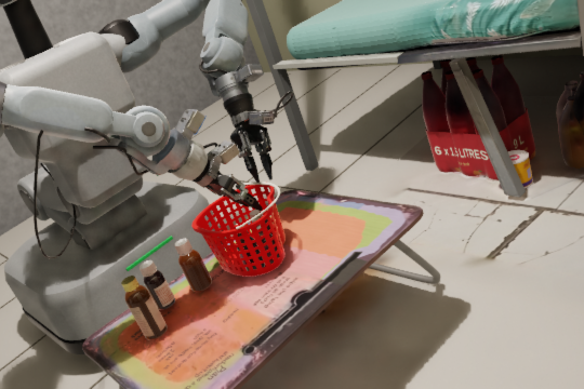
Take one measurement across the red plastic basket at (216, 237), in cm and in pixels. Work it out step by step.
Actual size ≈ 17.0 cm
Opposite edges: (215, 256), (277, 210)
Size in the image = √((277 − 215)² + (256 − 210)²) = 77 px
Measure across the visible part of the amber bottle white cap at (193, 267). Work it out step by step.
Actual size ≈ 8.8 cm
Opposite edges: (187, 254), (204, 289)
Size in the image = √((204 − 187)² + (289 − 254)²) = 39 px
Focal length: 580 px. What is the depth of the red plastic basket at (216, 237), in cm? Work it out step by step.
Depth = focal length × actual size / size in the image = 580 × 17.0 / 77 = 128.1 cm
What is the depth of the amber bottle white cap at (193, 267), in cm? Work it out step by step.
Depth = focal length × actual size / size in the image = 580 × 8.8 / 39 = 130.9 cm
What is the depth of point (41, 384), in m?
1.644
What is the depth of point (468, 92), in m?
1.516
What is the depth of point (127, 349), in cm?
116.5
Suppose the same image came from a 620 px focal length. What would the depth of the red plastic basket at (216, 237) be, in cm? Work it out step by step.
Depth = focal length × actual size / size in the image = 620 × 17.0 / 77 = 136.9 cm
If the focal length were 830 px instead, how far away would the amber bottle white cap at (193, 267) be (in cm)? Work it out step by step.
Depth = focal length × actual size / size in the image = 830 × 8.8 / 39 = 187.3 cm
